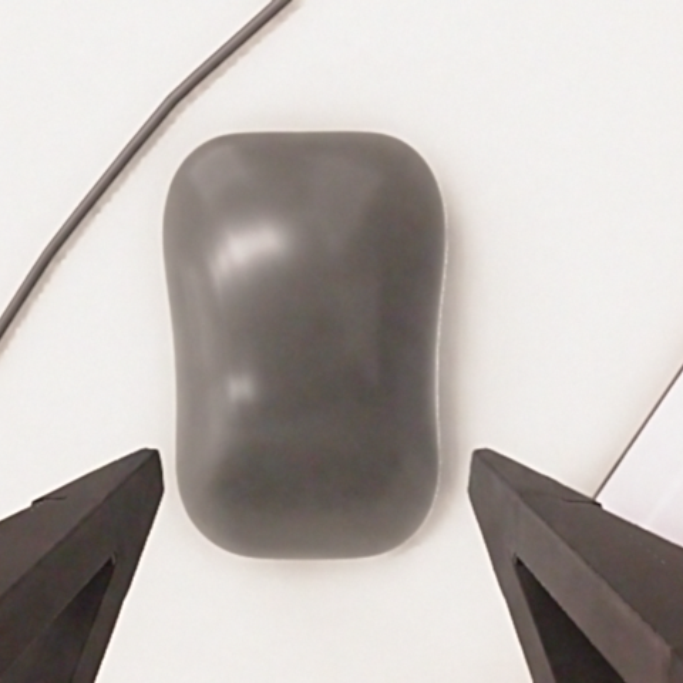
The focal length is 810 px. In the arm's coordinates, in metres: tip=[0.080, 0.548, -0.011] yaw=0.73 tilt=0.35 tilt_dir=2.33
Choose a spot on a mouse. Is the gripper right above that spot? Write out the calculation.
Mouse: pixel (340, 249)
Going straight down, the gripper lands at: (311, 441)
Error right in the image ≈ 0.006 m
Error up in the image ≈ 0.041 m
Image right, in the arm's axes = (cos(yaw), sin(yaw)) = (cos(0.73), sin(0.73)) = (0.745, 0.667)
Image up, in the arm's axes = (-sin(yaw), cos(yaw)) = (-0.667, 0.745)
Move = error right * image right + error up * image up = 0.006 * (0.745, 0.667) + 0.041 * (-0.667, 0.745) = (-0.023, 0.035) m
Target = tip + move = (0.080, 0.548) + (-0.023, 0.035) = (0.057, 0.583) m
Length of the move = sqrt((-0.023)^2 + 0.035^2) = 0.042 m
Lined up (within 0.02 m)? 0.042 >= 0.02, so no
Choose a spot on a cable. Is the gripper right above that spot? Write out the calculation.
Cable: pixel (211, 63)
Going straight down, the gripper lands at: (311, 441)
Error right in the image ≈ -0.023 m
Error up in the image ≈ 0.081 m
Image right, in the arm's axes = (cos(yaw), sin(yaw)) = (cos(0.73), sin(0.73)) = (0.745, 0.667)
Image up, in the arm's axes = (-sin(yaw), cos(yaw)) = (-0.667, 0.745)
Move = error right * image right + error up * image up = -0.023 * (0.745, 0.667) + 0.081 * (-0.667, 0.745) = (-0.071, 0.045) m
Target = tip + move = (0.080, 0.548) + (-0.071, 0.045) = (0.009, 0.593) m
Length of the move = sqrt((-0.071)^2 + 0.045^2) = 0.084 m
Lined up (within 0.02 m)? 0.084 >= 0.02, so no
